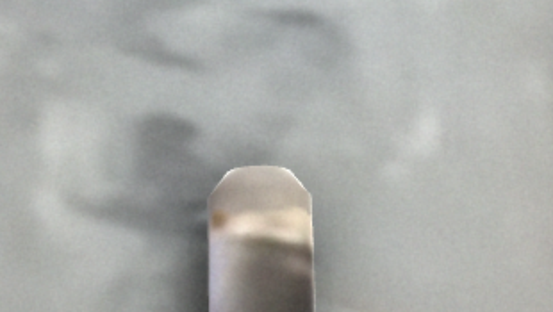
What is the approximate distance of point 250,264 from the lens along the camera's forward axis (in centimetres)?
8.1

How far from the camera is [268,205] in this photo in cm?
8.3

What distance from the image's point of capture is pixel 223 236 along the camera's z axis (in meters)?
0.08

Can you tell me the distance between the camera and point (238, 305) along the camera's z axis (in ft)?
0.26

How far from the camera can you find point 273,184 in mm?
85

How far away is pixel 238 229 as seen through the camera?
0.271 feet

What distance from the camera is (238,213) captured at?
83 millimetres

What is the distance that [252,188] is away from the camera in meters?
0.08

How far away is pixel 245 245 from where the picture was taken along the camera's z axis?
0.08 m
